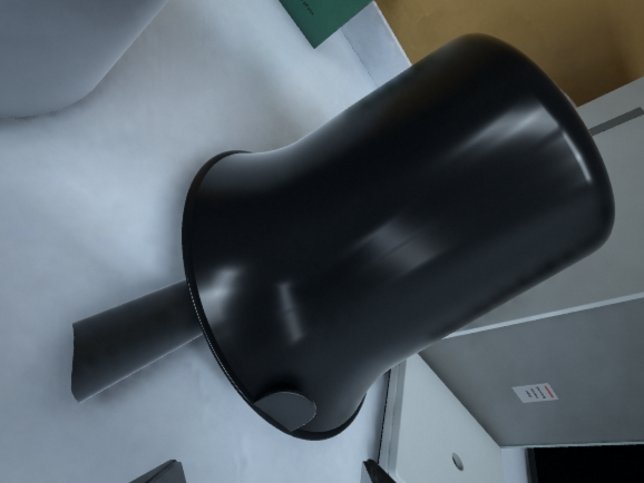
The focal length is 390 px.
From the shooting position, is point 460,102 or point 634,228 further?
point 634,228

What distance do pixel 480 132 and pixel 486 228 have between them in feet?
0.122

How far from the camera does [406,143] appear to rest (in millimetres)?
160

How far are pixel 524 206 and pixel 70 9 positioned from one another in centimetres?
16.6

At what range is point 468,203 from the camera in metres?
0.152

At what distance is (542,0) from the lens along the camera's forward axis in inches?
17.36

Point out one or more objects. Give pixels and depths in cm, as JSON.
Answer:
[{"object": "black bin", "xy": [351, 245], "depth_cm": 16.0}, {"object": "dark grey bar", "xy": [115, 339], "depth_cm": 13.1}]

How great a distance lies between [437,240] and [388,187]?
29 millimetres

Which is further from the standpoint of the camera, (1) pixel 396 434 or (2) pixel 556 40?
(2) pixel 556 40

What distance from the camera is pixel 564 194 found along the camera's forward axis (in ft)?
0.494

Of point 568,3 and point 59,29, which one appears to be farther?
point 568,3

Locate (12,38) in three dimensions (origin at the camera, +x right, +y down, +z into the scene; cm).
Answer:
(-9.2, -6.1, 11.4)

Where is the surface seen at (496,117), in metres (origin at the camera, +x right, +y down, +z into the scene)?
(0.067, -0.048, 0.150)

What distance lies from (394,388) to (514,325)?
0.093 m

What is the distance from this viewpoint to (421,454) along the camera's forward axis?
0.262 metres

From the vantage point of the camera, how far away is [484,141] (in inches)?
5.92

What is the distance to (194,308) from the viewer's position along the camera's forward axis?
6.18 inches

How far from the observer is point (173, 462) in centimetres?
9.1
